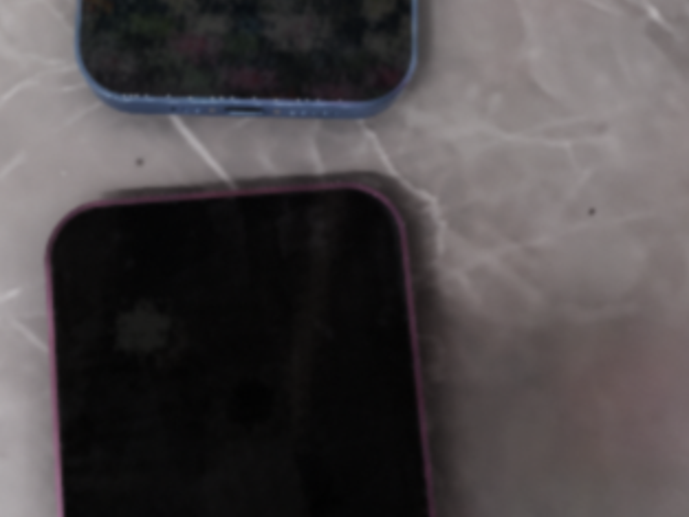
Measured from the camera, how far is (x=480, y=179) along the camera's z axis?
0.163 metres

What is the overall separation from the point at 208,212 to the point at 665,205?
0.099 meters

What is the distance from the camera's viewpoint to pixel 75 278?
136 mm

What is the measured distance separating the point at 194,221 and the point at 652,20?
0.113 m

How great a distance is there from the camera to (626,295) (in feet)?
0.531

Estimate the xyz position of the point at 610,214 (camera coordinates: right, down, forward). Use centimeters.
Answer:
(5.6, -0.9, 16.5)

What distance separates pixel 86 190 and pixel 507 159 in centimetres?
9.1

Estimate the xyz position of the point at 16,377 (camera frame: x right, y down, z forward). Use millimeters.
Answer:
(-68, 25, 140)

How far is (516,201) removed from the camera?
0.534 feet

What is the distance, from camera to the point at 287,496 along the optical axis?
5.27 inches

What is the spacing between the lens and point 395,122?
0.163 meters

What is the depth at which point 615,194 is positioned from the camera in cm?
16.6

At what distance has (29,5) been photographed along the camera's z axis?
0.156 m
